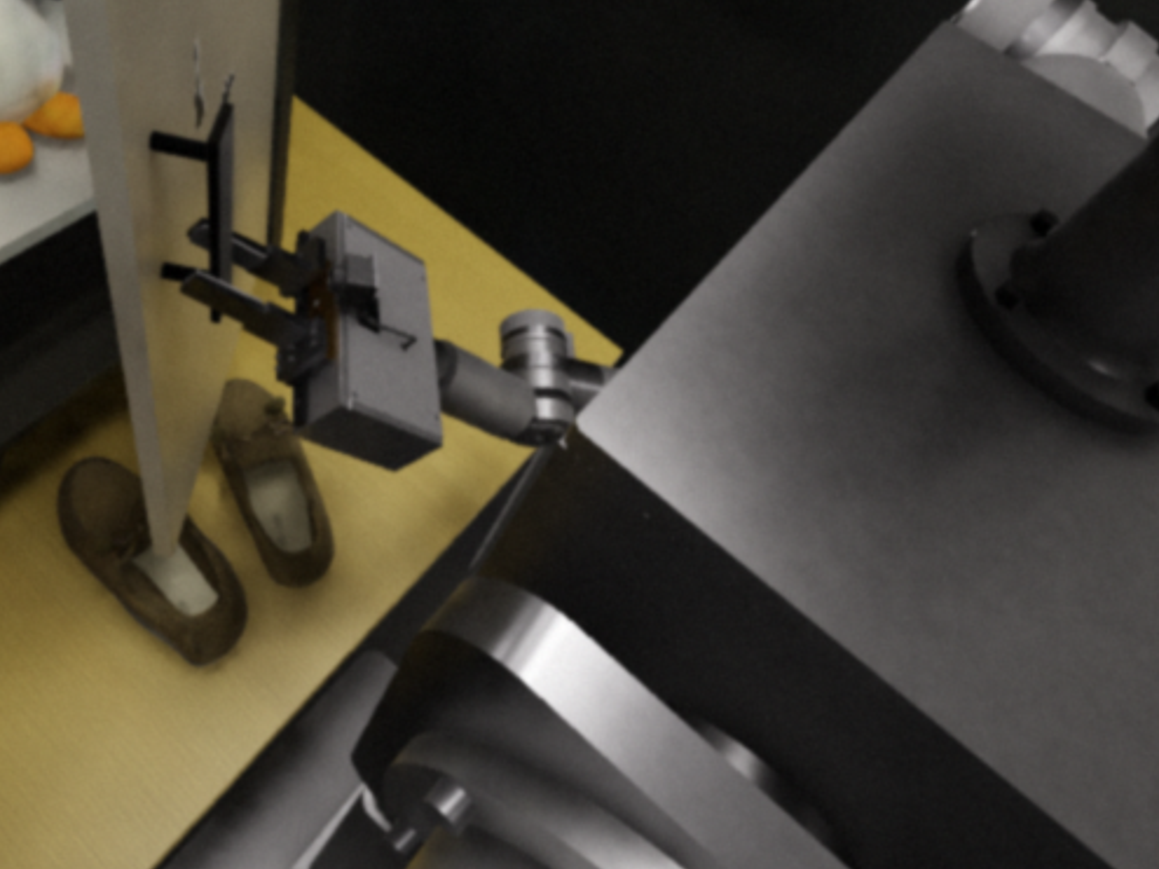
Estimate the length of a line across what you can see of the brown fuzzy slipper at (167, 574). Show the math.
Real size ≈ 23.7 cm
Edges: (68, 470), (234, 644)
Size in the image = √((234 − 68)² + (644 − 470)²) = 240 px
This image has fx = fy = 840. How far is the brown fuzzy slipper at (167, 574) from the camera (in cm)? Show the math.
Depth = focal length × real size / size in the image = 840 × 23.7 / 240 = 83.0 cm
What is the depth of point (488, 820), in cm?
18.0
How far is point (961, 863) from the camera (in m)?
0.17
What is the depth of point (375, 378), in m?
0.50
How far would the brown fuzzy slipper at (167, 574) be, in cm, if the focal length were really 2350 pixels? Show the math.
Depth = focal length × real size / size in the image = 2350 × 23.7 / 240 = 232.1 cm
